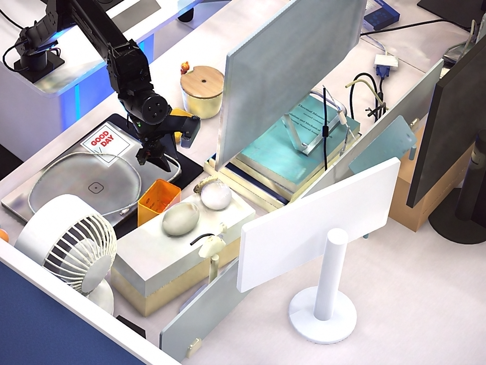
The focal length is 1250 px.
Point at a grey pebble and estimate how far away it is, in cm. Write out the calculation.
Location: (177, 220)
Edges: (164, 229), (197, 207)
Size in pixels = sqrt((197 - 164)**2 + (229 - 207)**2) = 40 px
Actual size ~ 8.4 cm
Depth = focal length * actual size / size in pixels = 1250 * 8.4 / 40 = 262.5 cm
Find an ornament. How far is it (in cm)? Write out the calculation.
Location: (219, 195)
Edges: (201, 180), (227, 205)
Size in pixels = sqrt((227 - 201)**2 + (205 - 180)**2) = 36 px
Actual size ~ 7.3 cm
Depth = focal length * actual size / size in pixels = 1250 * 7.3 / 36 = 253.5 cm
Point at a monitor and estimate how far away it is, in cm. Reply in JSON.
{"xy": [280, 78], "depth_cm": 250.6}
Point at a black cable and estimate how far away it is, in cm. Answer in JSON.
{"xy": [421, 23], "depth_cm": 307.1}
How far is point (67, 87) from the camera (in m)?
2.960
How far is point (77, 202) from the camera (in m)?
2.354
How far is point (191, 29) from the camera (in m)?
4.252
